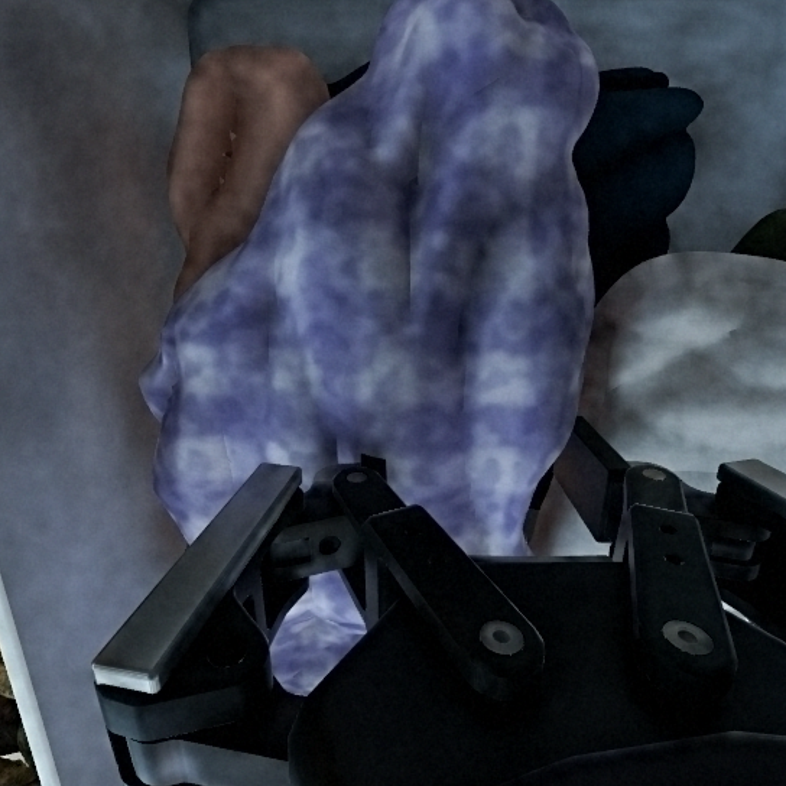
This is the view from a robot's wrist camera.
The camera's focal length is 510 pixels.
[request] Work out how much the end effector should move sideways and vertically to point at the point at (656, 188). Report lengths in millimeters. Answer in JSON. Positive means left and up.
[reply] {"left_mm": -64, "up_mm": 79}
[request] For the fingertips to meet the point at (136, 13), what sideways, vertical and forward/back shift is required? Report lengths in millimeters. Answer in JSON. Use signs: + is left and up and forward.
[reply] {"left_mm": 110, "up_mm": 132, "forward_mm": 43}
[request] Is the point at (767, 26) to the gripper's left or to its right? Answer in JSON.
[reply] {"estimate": "right"}
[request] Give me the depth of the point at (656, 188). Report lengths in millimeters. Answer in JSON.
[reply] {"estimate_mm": 172}
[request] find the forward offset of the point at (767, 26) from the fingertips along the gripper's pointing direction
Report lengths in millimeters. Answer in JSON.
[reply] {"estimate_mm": 94}
